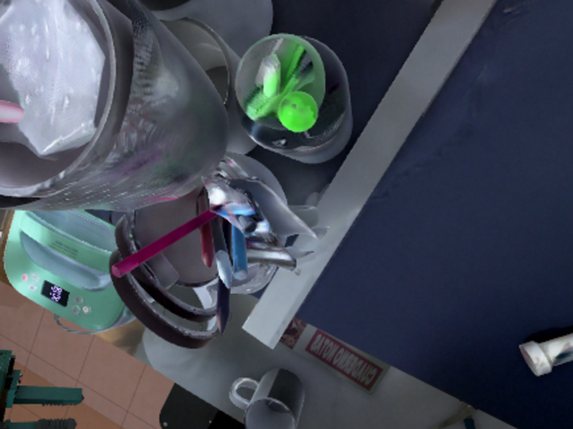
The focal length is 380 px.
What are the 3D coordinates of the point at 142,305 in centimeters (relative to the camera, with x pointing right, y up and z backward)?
(-8.2, -5.2, -21.6)

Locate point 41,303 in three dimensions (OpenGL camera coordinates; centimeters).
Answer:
(-43.3, -15.7, -65.7)

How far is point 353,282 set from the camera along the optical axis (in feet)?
1.044

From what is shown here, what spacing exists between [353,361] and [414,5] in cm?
55.5

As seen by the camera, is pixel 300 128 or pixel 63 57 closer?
pixel 63 57

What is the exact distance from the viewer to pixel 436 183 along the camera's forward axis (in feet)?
0.987

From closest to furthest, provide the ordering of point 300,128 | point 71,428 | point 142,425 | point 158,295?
point 300,128 → point 158,295 → point 71,428 → point 142,425

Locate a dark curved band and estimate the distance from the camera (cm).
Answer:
[179, 311], 23.1 cm

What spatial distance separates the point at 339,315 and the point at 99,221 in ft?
1.541

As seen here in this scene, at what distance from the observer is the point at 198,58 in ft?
0.954

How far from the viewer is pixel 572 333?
0.285 metres

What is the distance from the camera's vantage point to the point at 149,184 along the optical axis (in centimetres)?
16.7

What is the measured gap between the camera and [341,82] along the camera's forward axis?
19.0 centimetres

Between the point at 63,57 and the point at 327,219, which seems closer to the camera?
the point at 63,57

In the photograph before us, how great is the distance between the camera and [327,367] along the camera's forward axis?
2.226ft

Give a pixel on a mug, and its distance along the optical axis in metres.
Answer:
(287, 390), 0.635 metres

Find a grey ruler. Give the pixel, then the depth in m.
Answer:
[407, 90], 0.296 m

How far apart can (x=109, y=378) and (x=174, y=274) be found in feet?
5.628

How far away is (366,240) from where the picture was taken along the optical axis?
0.314 meters
